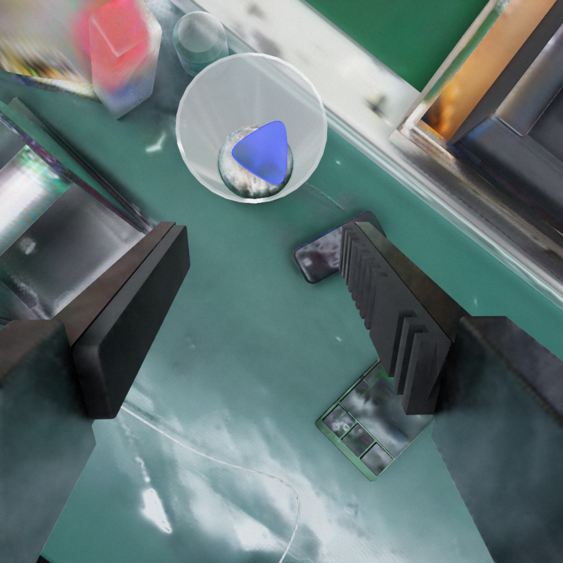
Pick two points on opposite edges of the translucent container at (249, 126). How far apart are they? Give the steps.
Real size ≈ 7.6 cm
Edges: (183, 94), (319, 161)
Size in the image = sqrt((319 - 183)^2 + (161 - 94)^2) = 152 px
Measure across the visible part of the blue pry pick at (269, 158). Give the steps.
Real size ≈ 3.4 cm
Edges: (252, 132), (283, 178)
Size in the image = sqrt((283 - 252)^2 + (178 - 132)^2) = 55 px
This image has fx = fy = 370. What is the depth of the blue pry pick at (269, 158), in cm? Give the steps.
Distance = focal length * real size / size in the image = 370 * 3.4 / 55 = 22.9 cm
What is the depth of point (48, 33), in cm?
20.1
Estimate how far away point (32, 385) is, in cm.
3.6
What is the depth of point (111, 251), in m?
0.23
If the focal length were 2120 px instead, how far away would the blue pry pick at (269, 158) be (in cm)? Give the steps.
Distance = focal length * real size / size in the image = 2120 * 3.4 / 55 = 131.1 cm
